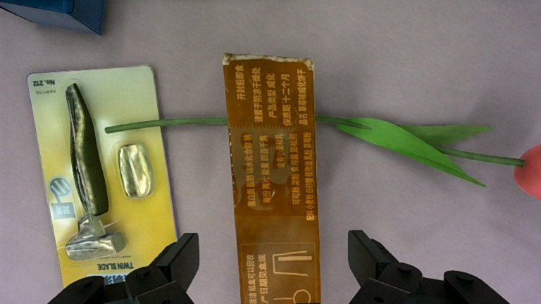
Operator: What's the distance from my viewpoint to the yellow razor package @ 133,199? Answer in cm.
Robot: The yellow razor package @ 133,199 appears at a camera distance of 18.1 centimetres.
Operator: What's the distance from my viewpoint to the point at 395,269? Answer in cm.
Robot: The point at 395,269 appears at a camera distance of 9.4 centimetres.
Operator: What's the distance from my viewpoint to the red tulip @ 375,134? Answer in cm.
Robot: The red tulip @ 375,134 appears at a camera distance of 18.0 centimetres.
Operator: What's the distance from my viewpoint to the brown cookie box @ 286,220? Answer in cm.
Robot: The brown cookie box @ 286,220 appears at a camera distance of 13.8 centimetres.
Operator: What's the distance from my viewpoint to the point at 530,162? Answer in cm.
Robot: The point at 530,162 appears at a camera distance of 14.4 centimetres.
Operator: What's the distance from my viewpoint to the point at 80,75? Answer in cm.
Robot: The point at 80,75 appears at a camera distance of 18.2 centimetres.
